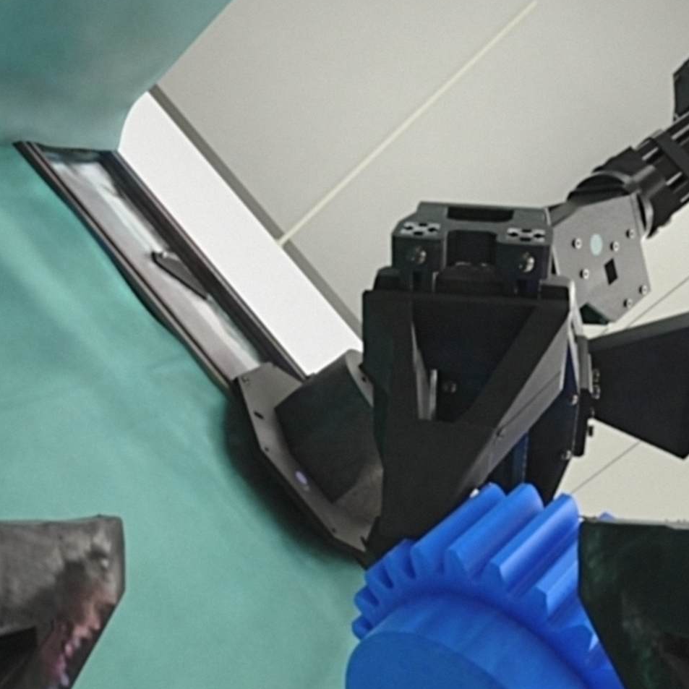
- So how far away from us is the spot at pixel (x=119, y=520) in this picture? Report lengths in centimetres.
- approximately 11.6 centimetres
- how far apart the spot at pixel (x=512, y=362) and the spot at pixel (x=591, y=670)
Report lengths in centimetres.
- approximately 8.3 centimetres
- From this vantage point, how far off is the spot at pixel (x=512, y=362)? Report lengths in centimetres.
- approximately 20.8 centimetres
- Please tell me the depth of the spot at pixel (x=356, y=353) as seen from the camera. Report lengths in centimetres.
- approximately 68.9 centimetres
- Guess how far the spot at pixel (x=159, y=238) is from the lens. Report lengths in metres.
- approximately 0.833 metres
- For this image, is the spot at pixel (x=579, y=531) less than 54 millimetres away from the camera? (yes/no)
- no
